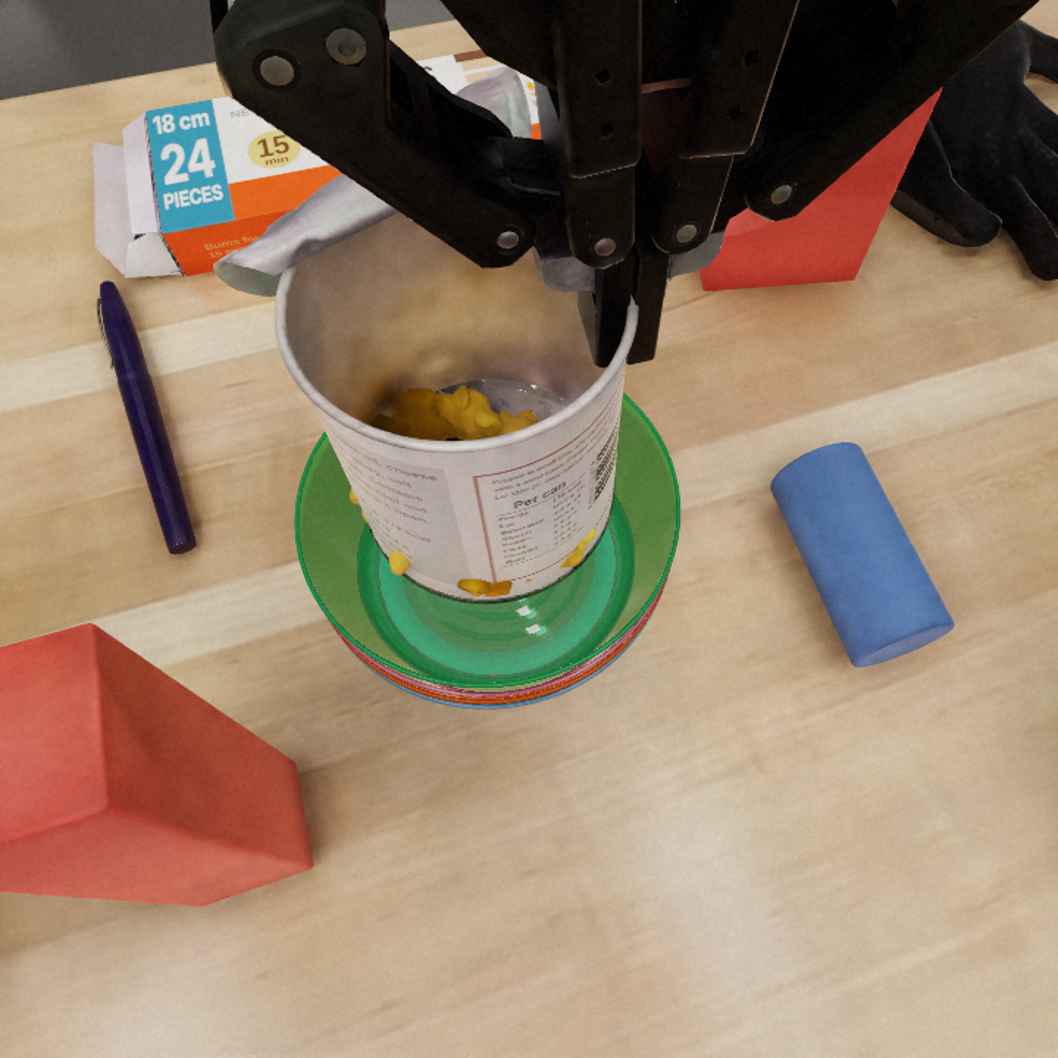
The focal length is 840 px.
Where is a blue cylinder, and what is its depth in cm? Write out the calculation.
Location: (882, 575)
Endpoints: (807, 452), (907, 653)
Size in the image = √((907 - 807)² + (653 - 452)²) = 225 px
Actual size ≈ 8.0 cm
Distance from the camera = focal length · actual size / size in the image = 840 · 8.0 / 225 = 29.9 cm
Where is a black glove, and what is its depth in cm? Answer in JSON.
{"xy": [1011, 172], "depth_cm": 42.0}
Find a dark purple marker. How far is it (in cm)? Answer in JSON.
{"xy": [169, 510], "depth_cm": 32.4}
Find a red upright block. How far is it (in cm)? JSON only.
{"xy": [71, 811], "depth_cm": 14.5}
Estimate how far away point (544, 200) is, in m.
0.151
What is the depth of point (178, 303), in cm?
38.1
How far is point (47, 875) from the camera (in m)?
0.171
